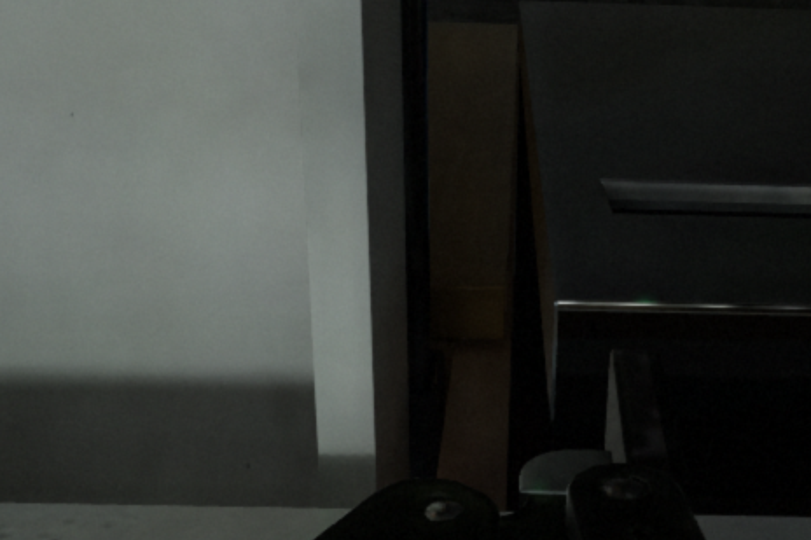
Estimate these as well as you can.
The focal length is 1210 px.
Which of point (x=439, y=138) and point (x=560, y=138) is closer to the fingertips of the robot arm?
A: point (x=439, y=138)
B: point (x=560, y=138)

B

